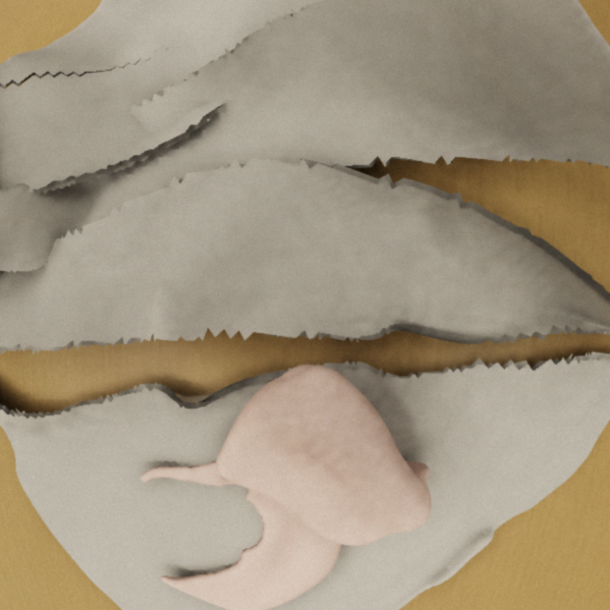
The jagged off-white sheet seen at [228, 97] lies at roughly 0.17 metres from the camera.
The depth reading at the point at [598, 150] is 0.11 metres.
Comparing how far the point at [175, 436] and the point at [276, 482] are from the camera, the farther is the point at [175, 436].
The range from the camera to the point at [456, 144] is 0.14 metres.
